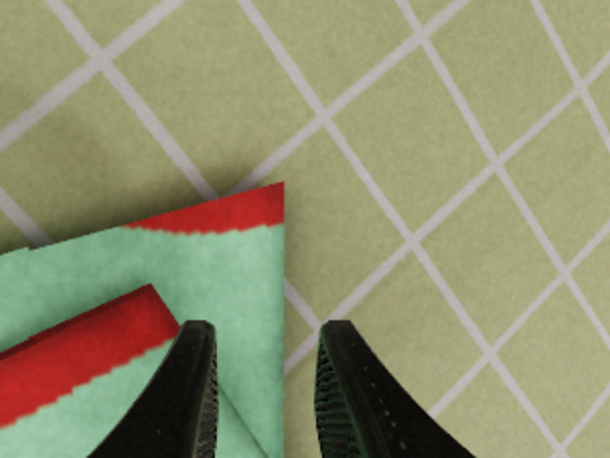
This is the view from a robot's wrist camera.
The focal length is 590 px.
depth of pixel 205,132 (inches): 5.9
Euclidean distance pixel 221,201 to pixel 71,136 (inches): 1.5
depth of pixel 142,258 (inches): 5.3
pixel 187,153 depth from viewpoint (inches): 5.8
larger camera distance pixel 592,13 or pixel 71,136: pixel 592,13
